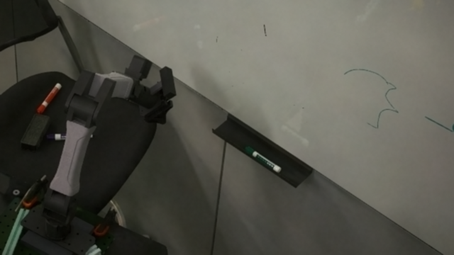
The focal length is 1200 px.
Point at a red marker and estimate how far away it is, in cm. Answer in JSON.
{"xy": [45, 103], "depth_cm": 367.9}
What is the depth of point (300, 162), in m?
3.434
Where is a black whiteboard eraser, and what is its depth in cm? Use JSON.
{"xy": [30, 142], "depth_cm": 355.2}
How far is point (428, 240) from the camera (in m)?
3.267
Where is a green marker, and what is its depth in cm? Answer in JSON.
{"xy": [274, 167], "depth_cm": 341.2}
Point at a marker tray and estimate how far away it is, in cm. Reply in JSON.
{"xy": [284, 160], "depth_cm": 345.6}
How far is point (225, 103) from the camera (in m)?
3.521
